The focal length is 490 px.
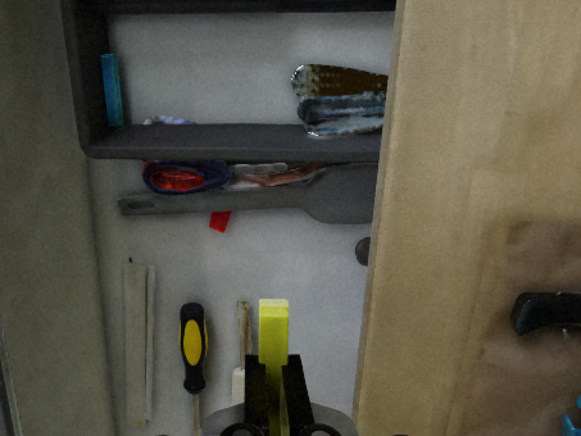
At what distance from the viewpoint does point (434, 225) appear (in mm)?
233

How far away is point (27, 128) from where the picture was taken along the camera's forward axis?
13.58 inches

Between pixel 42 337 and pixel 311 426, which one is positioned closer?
pixel 311 426

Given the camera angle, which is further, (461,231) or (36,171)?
(36,171)

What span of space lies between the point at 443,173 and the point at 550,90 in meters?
0.05

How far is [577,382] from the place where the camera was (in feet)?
0.81

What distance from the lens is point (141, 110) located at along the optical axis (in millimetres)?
410

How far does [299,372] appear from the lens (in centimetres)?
15.5

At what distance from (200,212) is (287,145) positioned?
0.11m

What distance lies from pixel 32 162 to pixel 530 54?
323 millimetres

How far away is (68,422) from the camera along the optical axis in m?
0.42

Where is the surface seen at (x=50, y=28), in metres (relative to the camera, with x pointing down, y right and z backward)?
(-0.147, -0.187, -0.370)

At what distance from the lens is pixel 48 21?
36.6cm

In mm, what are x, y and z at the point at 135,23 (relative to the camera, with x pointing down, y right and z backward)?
(-156, -126, -391)

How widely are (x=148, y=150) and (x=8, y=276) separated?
0.14m

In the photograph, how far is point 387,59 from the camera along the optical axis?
38.9cm

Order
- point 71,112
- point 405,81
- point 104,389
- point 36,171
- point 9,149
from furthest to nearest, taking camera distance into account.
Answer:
point 104,389, point 71,112, point 36,171, point 9,149, point 405,81
